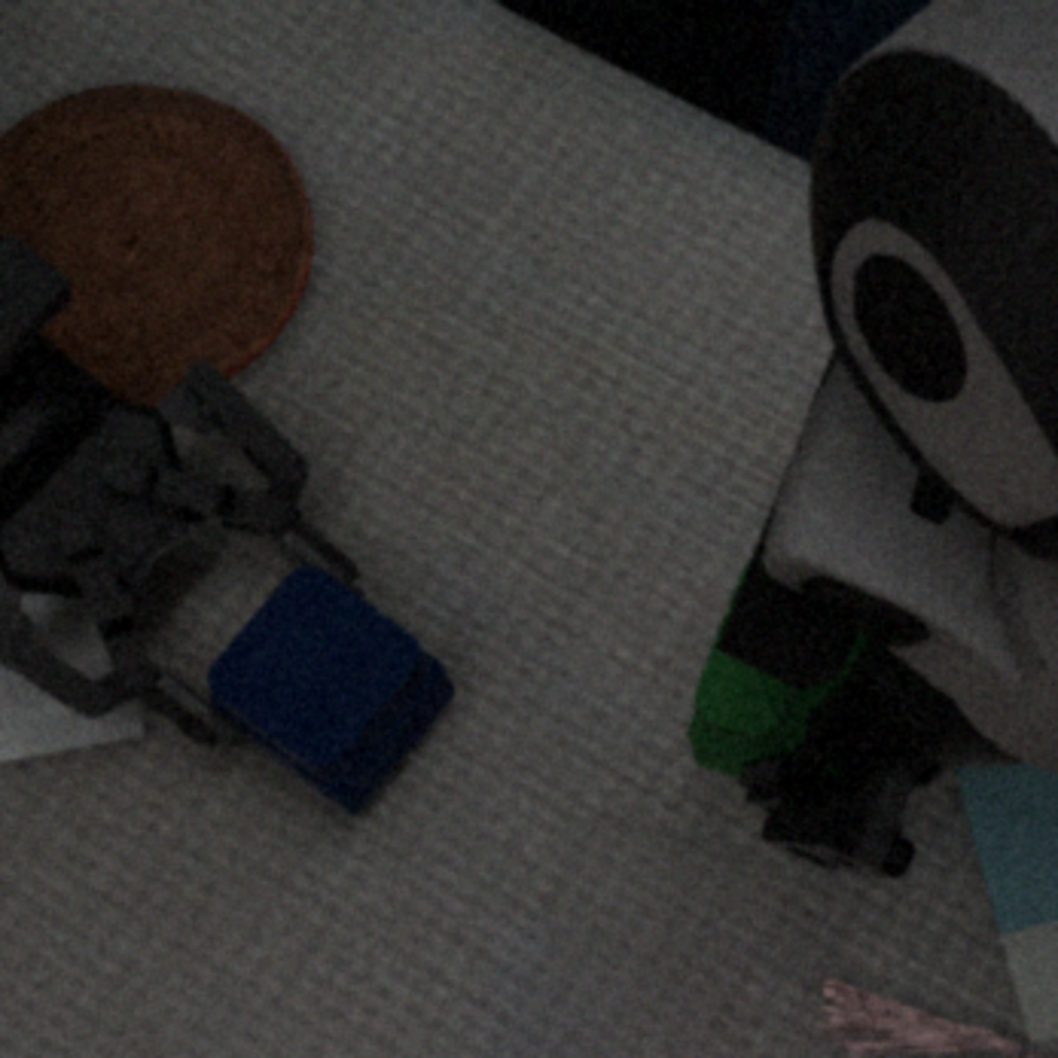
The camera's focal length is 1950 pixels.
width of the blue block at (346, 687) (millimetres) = 78
